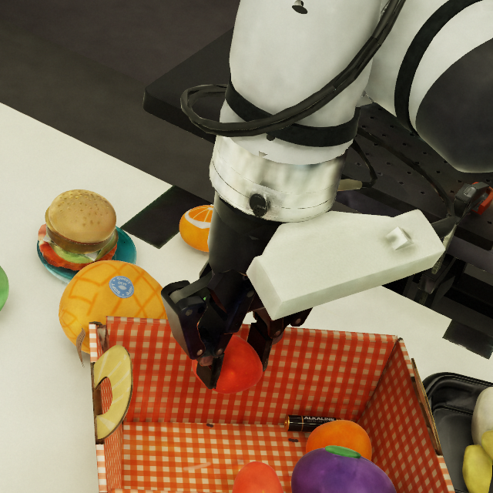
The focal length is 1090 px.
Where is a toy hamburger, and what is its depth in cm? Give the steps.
Pixel: (82, 219)
Opposite edges: (78, 189), (78, 270)
Size in pixels = 270 - 189 = 81 px
True size ≈ 7.9 cm
Distance from the camera = focal length * true size / size in pixels = 1090 * 7.9 / 81 = 106.3 cm
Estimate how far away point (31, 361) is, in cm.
96.2
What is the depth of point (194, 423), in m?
0.93
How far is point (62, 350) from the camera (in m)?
0.98
